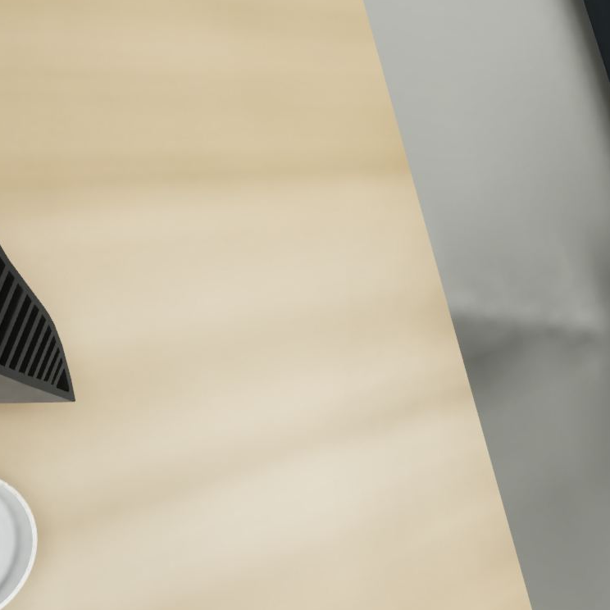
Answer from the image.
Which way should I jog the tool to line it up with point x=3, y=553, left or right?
left
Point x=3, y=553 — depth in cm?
18.7 centimeters
